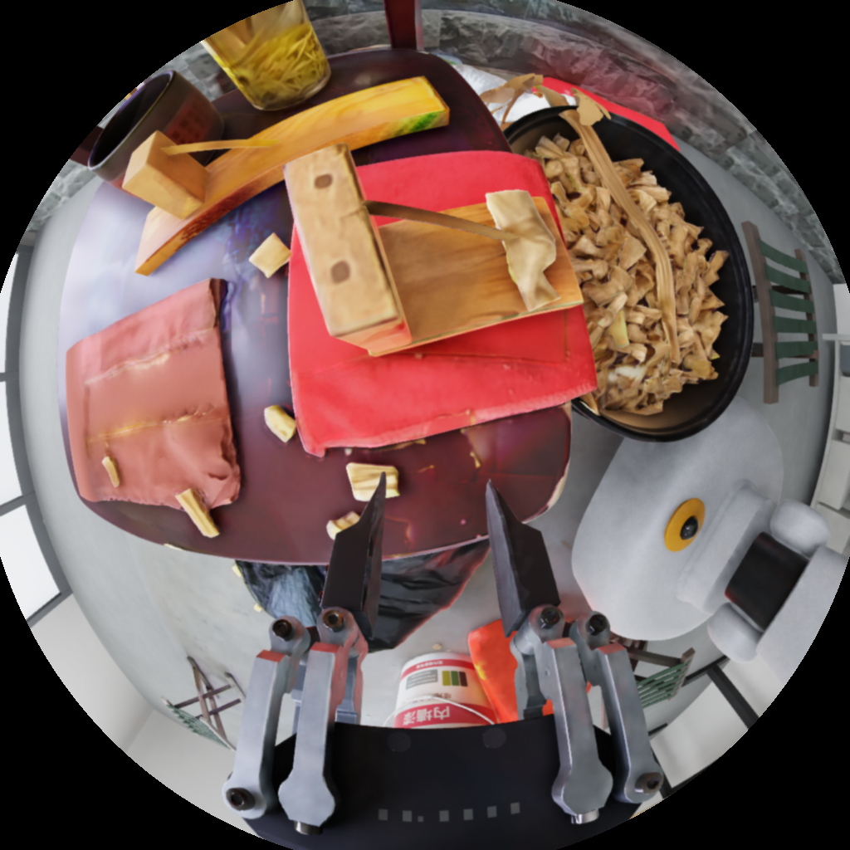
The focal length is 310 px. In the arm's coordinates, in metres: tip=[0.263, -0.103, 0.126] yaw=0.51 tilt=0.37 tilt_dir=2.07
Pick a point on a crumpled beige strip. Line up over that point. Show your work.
Crumpled beige strip: at (538, 255)
Where the gripper would land: (432, 455)
Offset right in the picture: about 0.042 m
Offset up in the picture: about 0.094 m
Picture right, in the arm's axes = (cos(yaw), sin(yaw)) = (cos(0.51), sin(0.51)) = (0.873, 0.488)
Picture up, in the arm's axes = (-sin(yaw), cos(yaw)) = (-0.488, 0.873)
Move = offset right * picture right + offset up * picture up = 0.042 * (0.873, 0.488) + 0.094 * (-0.488, 0.873) = (-0.009, 0.103) m
Target = tip + move = (0.263, -0.103) + (-0.009, 0.103) = (0.254, 0.000) m
Distance to move = sqrt((-0.009)^2 + 0.103^2) = 0.103 m
Already lined up (within 0.02 m)? 0.103 >= 0.02, so no
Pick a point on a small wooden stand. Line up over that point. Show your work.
Small wooden stand: at (448, 282)
Where the gripper would land: (432, 455)
Offset right in the picture: about 0.007 m
Offset up in the picture: about 0.083 m
Picture right, in the arm's axes = (cos(yaw), sin(yaw)) = (cos(0.51), sin(0.51)) = (0.873, 0.488)
Picture up, in the arm's axes = (-sin(yaw), cos(yaw)) = (-0.488, 0.873)
Move = offset right * picture right + offset up * picture up = 0.007 * (0.873, 0.488) + 0.083 * (-0.488, 0.873) = (-0.034, 0.076) m
Target = tip + move = (0.263, -0.103) + (-0.034, 0.076) = (0.229, -0.027) m
Distance to move = sqrt((-0.034)^2 + 0.076^2) = 0.083 m
Already lined up (within 0.02 m)? 0.083 >= 0.02, so no
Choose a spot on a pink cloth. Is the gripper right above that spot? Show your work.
Pink cloth: at (125, 397)
Where the gripper would land: (432, 455)
Offset right in the picture: about -0.231 m
Offset up in the picture: about 0.038 m
Picture right, in the arm's axes = (cos(yaw), sin(yaw)) = (cos(0.51), sin(0.51)) = (0.873, 0.488)
Picture up, in the arm's axes = (-sin(yaw), cos(yaw)) = (-0.488, 0.873)
Move = offset right * picture right + offset up * picture up = -0.231 * (0.873, 0.488) + 0.038 * (-0.488, 0.873) = (-0.220, -0.080) m
Target = tip + move = (0.263, -0.103) + (-0.220, -0.080) = (0.043, -0.183) m
Distance to move = sqrt((-0.220)^2 + (-0.080)^2) = 0.234 m
Lined up (within 0.02 m)? 0.234 >= 0.02, so no
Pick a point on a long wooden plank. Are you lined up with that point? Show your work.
Long wooden plank: at (373, 119)
Where the gripper would land: (432, 455)
Offset right in the picture: about -0.033 m
Offset up in the picture: about 0.197 m
Picture right, in the arm's axes = (cos(yaw), sin(yaw)) = (cos(0.51), sin(0.51)) = (0.873, 0.488)
Picture up, in the arm's axes = (-sin(yaw), cos(yaw)) = (-0.488, 0.873)
Move = offset right * picture right + offset up * picture up = -0.033 * (0.873, 0.488) + 0.197 * (-0.488, 0.873) = (-0.125, 0.156) m
Target = tip + move = (0.263, -0.103) + (-0.125, 0.156) = (0.138, 0.053) m
Distance to move = sqrt((-0.125)^2 + 0.156^2) = 0.200 m
Lined up (within 0.02 m)? 0.200 >= 0.02, so no
